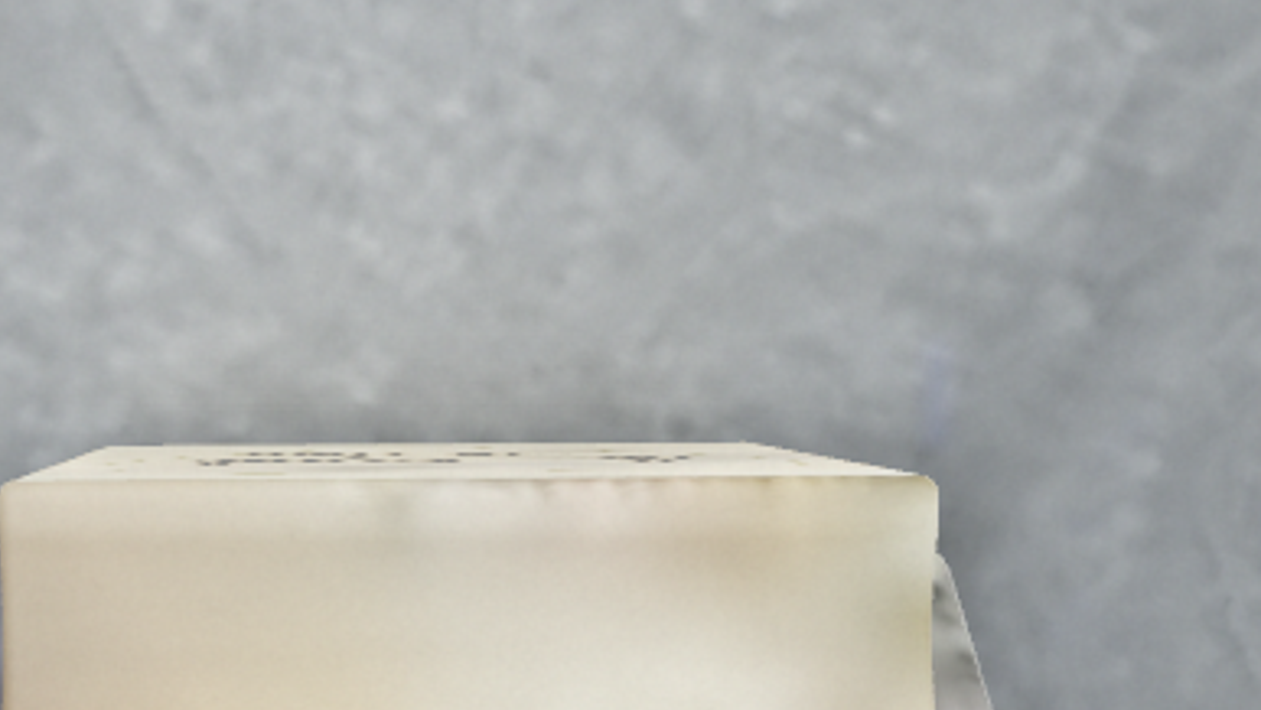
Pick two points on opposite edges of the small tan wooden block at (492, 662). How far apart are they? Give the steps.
True size ~ 5.0 cm
Edge pixels: (4, 662), (931, 662)
Size in the image = 931 - 4 = 927 px
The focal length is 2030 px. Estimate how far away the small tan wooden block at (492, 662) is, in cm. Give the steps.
Distance = focal length * true size / size in the image = 2030 * 5.0 / 927 = 10.9 cm
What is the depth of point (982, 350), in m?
0.157
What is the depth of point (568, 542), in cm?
10.8
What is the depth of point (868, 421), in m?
0.156
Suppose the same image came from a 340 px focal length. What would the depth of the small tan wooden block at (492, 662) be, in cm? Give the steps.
Distance = focal length * true size / size in the image = 340 * 5.0 / 927 = 1.8 cm
